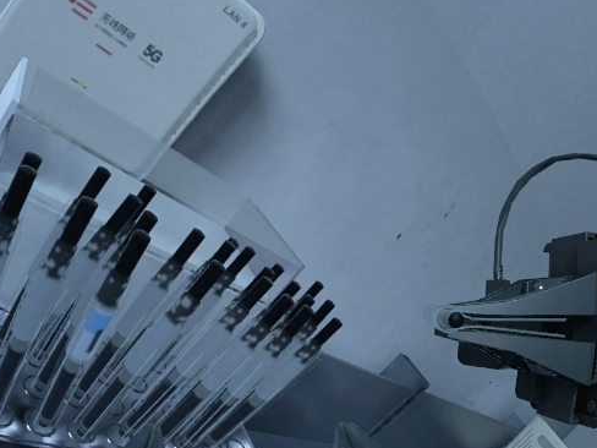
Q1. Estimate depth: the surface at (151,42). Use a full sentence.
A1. As far as I can tell, the surface at (151,42) is 29.1 centimetres from the camera.

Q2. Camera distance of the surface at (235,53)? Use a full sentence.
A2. In this image, the depth of the surface at (235,53) is roughly 32.6 centimetres.

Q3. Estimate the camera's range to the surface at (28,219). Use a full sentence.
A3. In camera coordinates, the surface at (28,219) has a depth of 16.9 centimetres.

